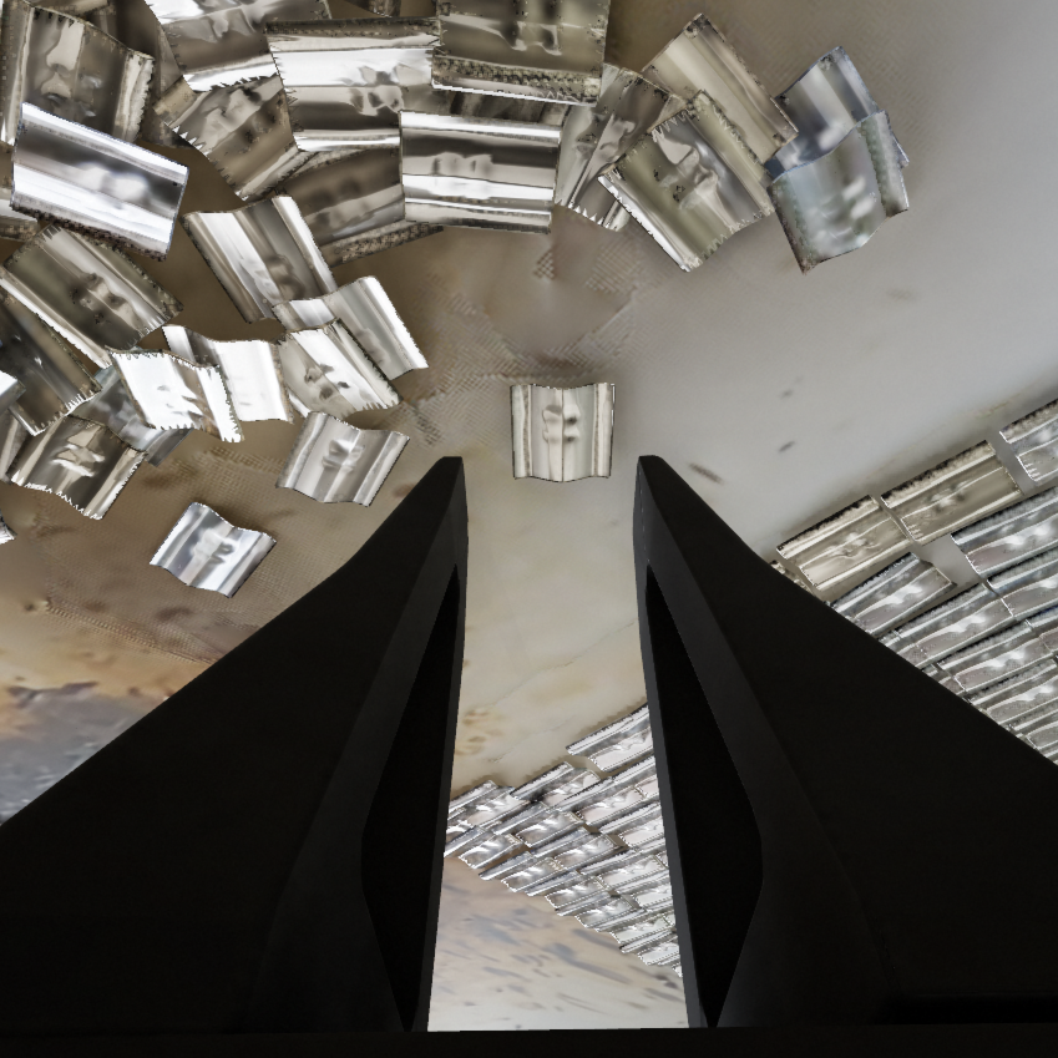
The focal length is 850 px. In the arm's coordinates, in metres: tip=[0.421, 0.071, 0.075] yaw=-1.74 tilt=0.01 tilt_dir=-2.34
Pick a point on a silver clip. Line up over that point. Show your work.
Silver clip: at (700, 151)
Going straight down, the gripper lands at: (549, 439)
Offset right in the picture ~ 0.018 m
Offset up in the picture ~ 0.046 m
Picture right, in the arm's axes = (cos(yaw), sin(yaw)) = (cos(-1.74), sin(-1.74)) = (-0.168, -0.986)
Picture up, in the arm's axes = (-sin(yaw), cos(yaw)) = (0.986, -0.168)
Move = offset right * picture right + offset up * picture up = 0.018 * (-0.168, -0.986) + 0.046 * (0.986, -0.168) = (0.042, -0.025) m
New position = tip + move = (0.421, 0.071) + (0.042, -0.025) = (0.463, 0.046) m
Length of the move = sqrt(0.042**2 + (-0.025)**2) = 0.049 m
Lined up before moving (within 0.02 m)? 0.049 >= 0.02, so no
